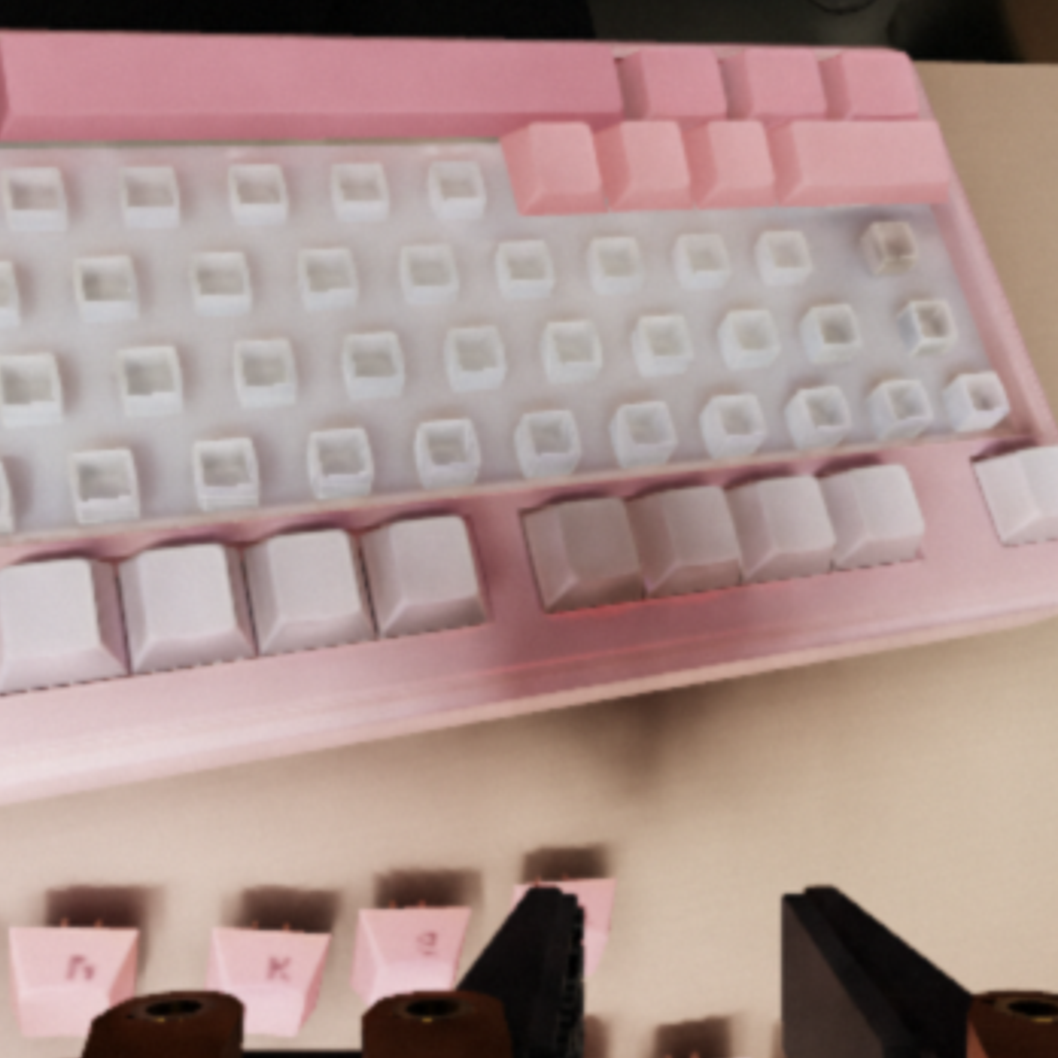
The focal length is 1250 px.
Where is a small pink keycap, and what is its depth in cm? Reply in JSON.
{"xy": [557, 180], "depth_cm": 23.9}
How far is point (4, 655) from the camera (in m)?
0.177
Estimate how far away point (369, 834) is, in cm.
22.3
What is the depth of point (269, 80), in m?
0.227
